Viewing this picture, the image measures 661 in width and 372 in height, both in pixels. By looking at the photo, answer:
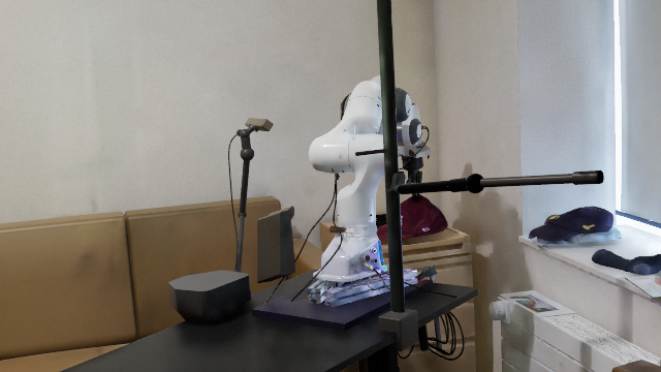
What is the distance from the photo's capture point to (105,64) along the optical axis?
3.94 metres

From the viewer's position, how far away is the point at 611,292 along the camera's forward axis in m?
3.05

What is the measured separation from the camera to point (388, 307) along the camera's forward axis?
2945mm

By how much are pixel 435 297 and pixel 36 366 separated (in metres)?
1.41

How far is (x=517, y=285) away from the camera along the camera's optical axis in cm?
367.9

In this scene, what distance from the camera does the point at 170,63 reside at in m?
4.00

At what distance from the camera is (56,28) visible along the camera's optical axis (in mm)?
3883

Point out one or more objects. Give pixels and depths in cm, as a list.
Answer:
- dark blue cap (597,219): 339.6 cm
- dark red cap (416,214): 384.3 cm
- dark grey block (218,291): 291.0 cm

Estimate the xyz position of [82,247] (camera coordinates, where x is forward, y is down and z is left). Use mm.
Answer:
(3846, 220, 890)

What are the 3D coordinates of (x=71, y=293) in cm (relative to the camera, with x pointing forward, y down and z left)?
(383.2, 38.5, 92.4)

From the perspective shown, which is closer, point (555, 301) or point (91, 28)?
point (555, 301)

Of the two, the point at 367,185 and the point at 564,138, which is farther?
the point at 564,138

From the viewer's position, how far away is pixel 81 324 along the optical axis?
3839 millimetres

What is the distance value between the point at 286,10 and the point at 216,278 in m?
1.44

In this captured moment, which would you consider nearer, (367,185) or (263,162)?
(367,185)

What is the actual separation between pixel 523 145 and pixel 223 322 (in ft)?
4.06

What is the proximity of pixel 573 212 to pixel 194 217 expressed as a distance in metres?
1.38

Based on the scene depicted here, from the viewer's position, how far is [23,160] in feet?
12.85
